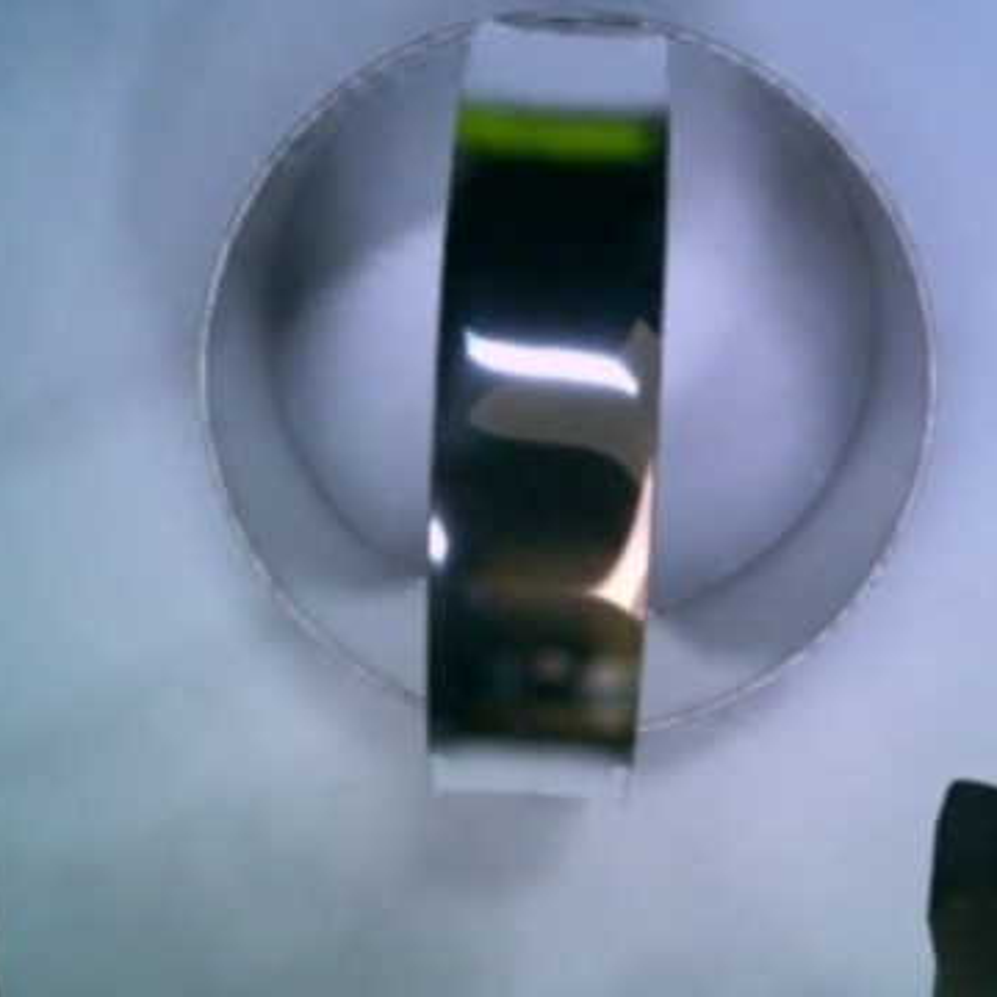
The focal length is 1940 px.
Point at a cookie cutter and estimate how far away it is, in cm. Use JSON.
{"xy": [522, 342], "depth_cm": 12.5}
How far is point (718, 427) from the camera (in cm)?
20.4
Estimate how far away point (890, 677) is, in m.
0.21
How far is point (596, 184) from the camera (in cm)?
12.9
